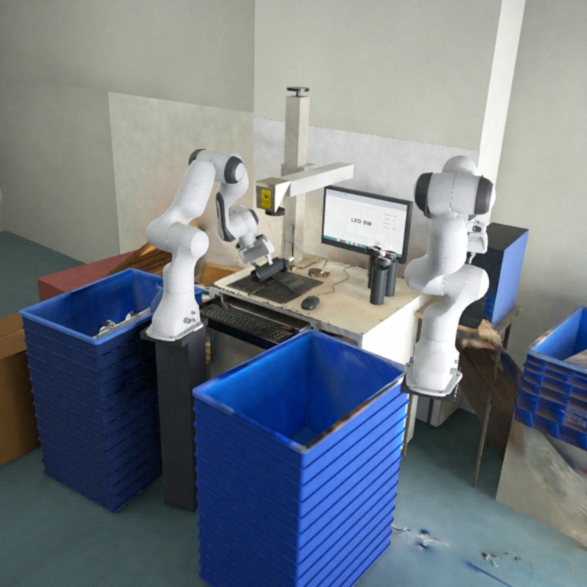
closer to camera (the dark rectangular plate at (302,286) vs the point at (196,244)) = The point at (196,244)
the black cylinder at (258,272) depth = 9 ft
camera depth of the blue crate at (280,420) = 8 ft
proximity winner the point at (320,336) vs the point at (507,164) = The point at (320,336)
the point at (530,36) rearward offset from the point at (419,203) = 3 ft
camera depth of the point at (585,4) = 8 ft
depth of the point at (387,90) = 9 ft
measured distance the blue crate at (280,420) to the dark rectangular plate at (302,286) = 2 ft
